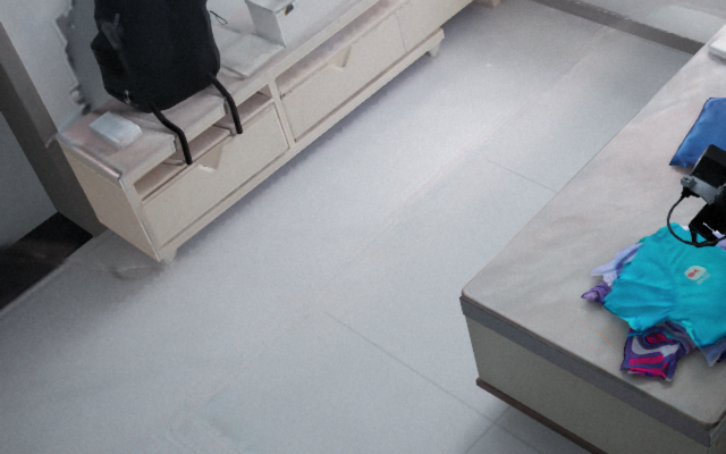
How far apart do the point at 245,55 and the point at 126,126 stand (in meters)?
0.471

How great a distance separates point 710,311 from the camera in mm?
2474

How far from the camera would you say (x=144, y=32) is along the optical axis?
11.173 feet

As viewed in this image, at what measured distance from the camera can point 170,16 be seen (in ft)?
11.160

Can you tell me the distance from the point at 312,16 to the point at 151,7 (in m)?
0.589

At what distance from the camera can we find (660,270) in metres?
2.587

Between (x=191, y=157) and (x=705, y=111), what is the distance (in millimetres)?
1571

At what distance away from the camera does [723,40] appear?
3181 millimetres

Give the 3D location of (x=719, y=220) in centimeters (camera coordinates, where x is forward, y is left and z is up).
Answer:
(221.1, -71.1, 1.2)

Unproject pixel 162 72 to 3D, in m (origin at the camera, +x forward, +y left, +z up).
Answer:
(3.478, 0.627, 0.485)

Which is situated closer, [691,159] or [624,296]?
[624,296]

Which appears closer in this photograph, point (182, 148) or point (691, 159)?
point (691, 159)

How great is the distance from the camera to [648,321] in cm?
249.1

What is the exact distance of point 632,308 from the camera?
2.529 m

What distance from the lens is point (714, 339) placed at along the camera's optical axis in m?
2.416

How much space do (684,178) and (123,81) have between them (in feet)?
6.285

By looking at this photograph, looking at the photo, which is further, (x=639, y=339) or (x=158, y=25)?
(x=158, y=25)

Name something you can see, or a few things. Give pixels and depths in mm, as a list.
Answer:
- small white box (117,126): 3522 mm
- lilac shirt (629,254): 2679 mm
- backpack (166,61): 3456 mm
